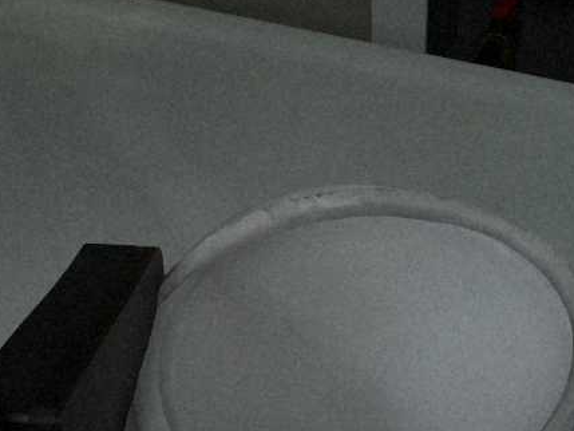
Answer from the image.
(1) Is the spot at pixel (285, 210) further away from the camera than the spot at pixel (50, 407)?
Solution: Yes.
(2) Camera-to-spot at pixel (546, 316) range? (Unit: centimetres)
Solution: About 10.5 cm.
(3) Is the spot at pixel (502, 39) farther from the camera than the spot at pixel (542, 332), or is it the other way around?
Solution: The spot at pixel (502, 39).
